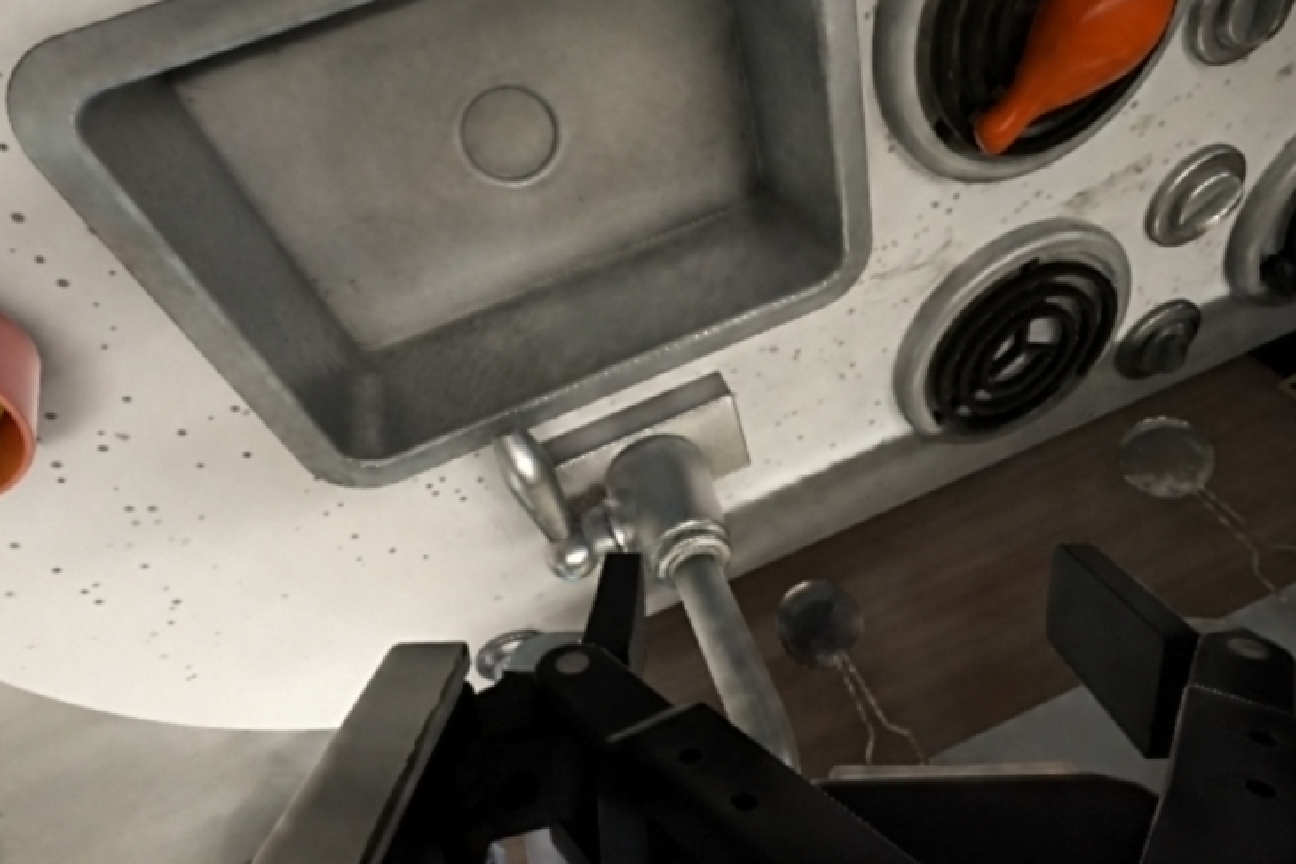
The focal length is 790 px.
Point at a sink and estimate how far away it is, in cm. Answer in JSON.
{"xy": [627, 137], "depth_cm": 34.5}
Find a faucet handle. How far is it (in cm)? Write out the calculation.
Location: (508, 444)
Edges: (517, 422), (591, 571)
Span in pixels = √((591 − 517)² + (571 − 422)²) = 166 px
Physical span ≈ 7.1 cm
Distance from the camera = focal length × physical span ÷ span in pixels = 790 × 7.1 ÷ 166 = 33.8 cm
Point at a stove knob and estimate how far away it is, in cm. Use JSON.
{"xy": [1250, 0], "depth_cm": 31.7}
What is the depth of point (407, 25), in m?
0.290
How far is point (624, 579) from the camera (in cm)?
13.9
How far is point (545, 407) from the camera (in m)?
0.339
